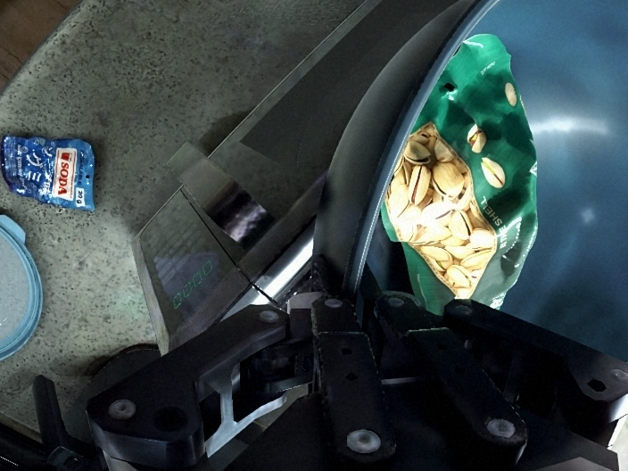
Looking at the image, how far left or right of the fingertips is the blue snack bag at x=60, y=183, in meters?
left 0.253 metres
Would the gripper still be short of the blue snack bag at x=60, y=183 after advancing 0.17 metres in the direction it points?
yes
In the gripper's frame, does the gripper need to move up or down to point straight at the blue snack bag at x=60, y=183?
down
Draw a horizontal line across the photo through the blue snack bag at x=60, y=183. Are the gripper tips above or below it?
below
